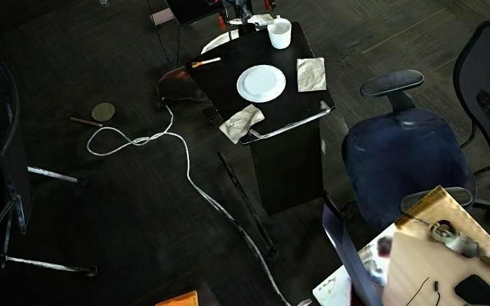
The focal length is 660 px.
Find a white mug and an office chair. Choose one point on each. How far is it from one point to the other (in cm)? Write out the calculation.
White mug: at (277, 30), depth ≈ 266.8 cm
Office chair: at (16, 178), depth ≈ 245.3 cm
Offset in the image plane ≈ 114.3 cm
Depth offset = 266.8 - 245.3 = 21.5 cm
Total distance = √(offset in the image plane² + depth offset²) = √(114.3² + 21.5²) = 116.3 cm
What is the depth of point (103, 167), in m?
3.303
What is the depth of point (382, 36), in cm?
357.2
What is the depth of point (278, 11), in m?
3.785
